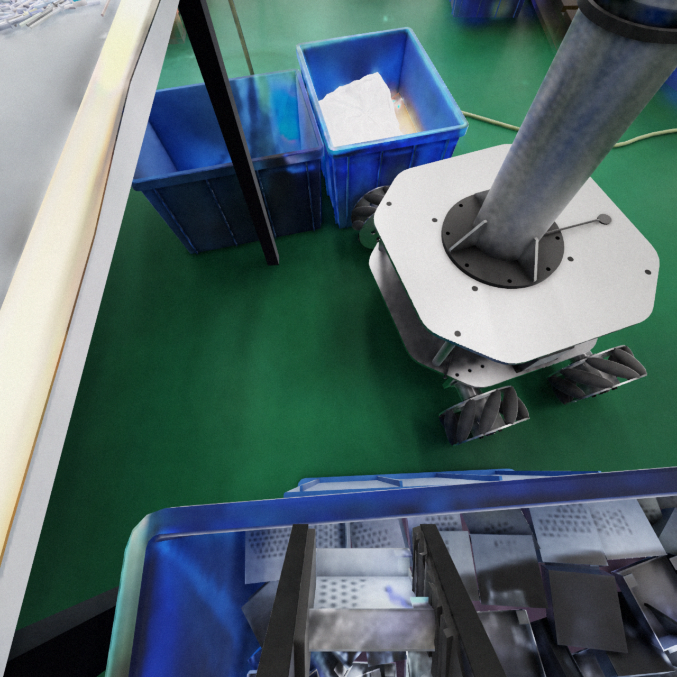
Of the perforated metal bracket near (393, 618) and the grey square metal plate near (591, 595), the camera is closer to the perforated metal bracket.
Of the surface at (518, 572) and the surface at (585, 286), the one sitting further away is the surface at (585, 286).
Between the surface at (445, 275) and the surface at (38, 661), the one closer to the camera is the surface at (38, 661).
From where the picture was taken, the surface at (104, 98) is about 204mm away.
The camera depth at the surface at (410, 581) is 144mm.
Straight-line distance, the surface at (445, 275) to the perforated metal bracket near (393, 618): 645mm.
